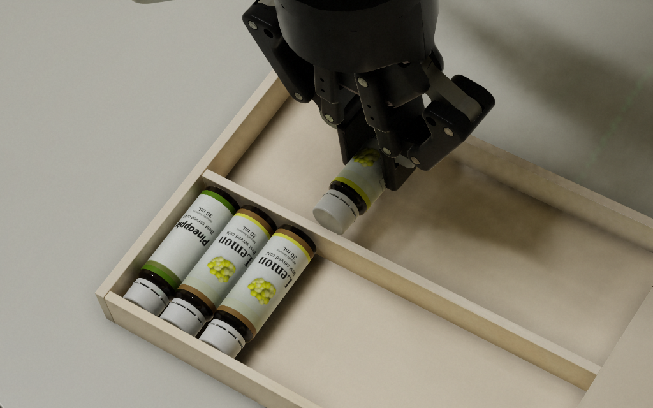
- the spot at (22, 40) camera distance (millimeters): 1023
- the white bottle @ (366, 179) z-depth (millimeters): 891
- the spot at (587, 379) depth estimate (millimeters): 844
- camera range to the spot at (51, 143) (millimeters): 980
